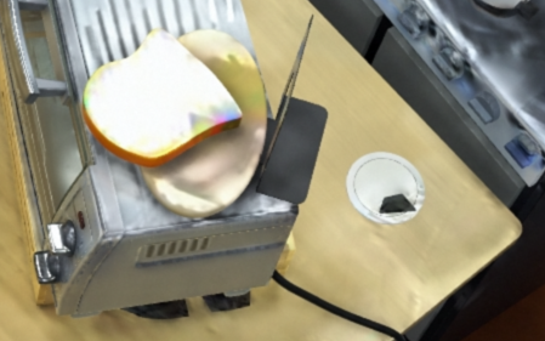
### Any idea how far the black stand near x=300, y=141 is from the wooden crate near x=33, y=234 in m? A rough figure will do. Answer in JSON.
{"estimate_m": 0.3}

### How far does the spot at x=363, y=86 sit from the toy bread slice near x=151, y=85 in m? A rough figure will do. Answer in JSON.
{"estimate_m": 0.5}

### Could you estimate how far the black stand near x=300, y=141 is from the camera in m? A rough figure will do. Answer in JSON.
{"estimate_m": 1.8}

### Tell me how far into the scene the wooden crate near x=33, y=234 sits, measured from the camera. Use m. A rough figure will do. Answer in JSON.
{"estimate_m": 1.9}

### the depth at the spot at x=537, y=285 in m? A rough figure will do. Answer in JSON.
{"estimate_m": 2.8}

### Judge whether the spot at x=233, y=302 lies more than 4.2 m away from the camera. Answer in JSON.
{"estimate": false}

